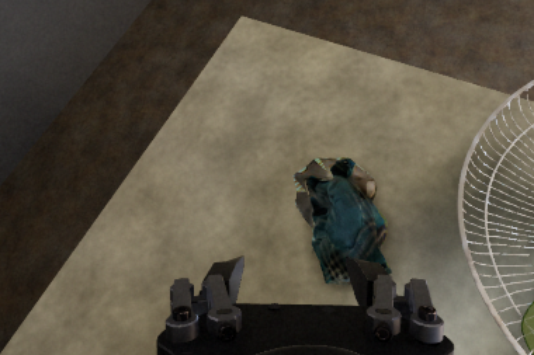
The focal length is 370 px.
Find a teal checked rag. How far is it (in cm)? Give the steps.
Position in the image: (339, 208)
Edge pixels: (312, 227), (379, 209)
Apparent size = √((379 − 312)² + (227 − 209)²) = 69 px
Actual size ≈ 8.3 cm
Distance = focal length × actual size ÷ apparent size = 370 × 8.3 ÷ 69 = 44.5 cm
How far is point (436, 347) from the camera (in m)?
0.11
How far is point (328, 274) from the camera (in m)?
0.41
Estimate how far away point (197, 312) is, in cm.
15.8
